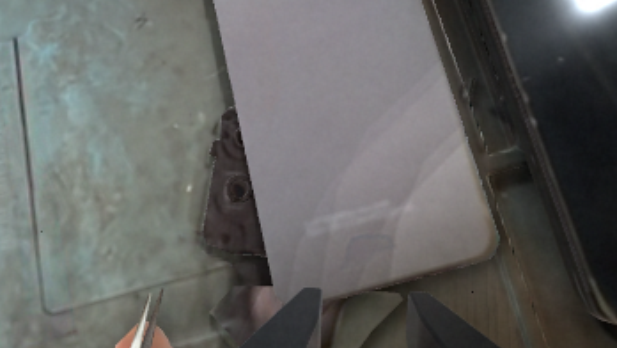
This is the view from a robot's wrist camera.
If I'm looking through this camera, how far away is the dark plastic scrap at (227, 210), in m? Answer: Close to 0.162 m.
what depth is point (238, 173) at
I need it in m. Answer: It's about 0.164 m away.
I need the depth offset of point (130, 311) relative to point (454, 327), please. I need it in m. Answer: 0.080 m more distance.
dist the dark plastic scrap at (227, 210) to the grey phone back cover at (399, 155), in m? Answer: Around 0.060 m.
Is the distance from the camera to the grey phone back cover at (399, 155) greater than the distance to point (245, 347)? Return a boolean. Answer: true
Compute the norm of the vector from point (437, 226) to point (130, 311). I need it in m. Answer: Estimated: 0.105 m.
